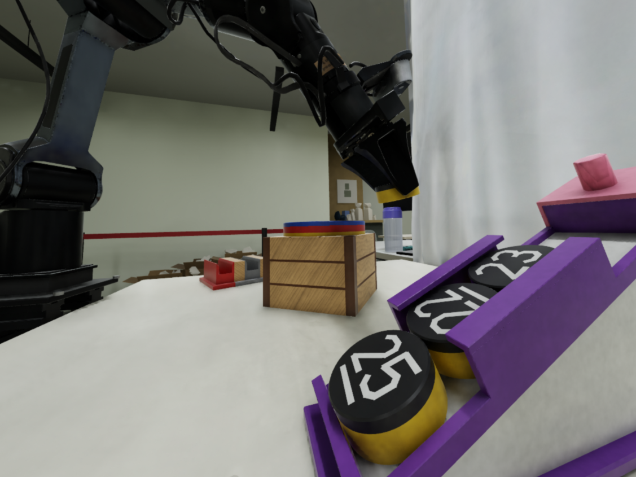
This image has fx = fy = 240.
- Would you mind estimating how wide the crate at column 347, row 283 is?
- 3.8in
- I'd like the distance from the camera to the rack at column 240, row 273.
- 18.3in
- Please estimate how far the crate at column 347, row 283 lies from the rack at column 240, row 273.
- 10.7in
